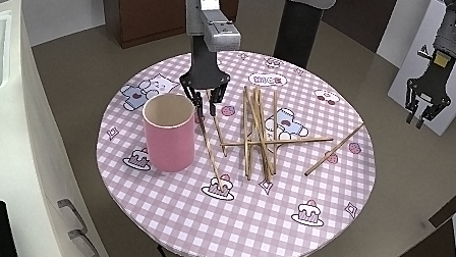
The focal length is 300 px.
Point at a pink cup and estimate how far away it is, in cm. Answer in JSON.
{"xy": [172, 130], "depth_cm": 42.5}
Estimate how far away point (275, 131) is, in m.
0.60
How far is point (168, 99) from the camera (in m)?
0.48
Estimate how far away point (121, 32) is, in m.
1.99
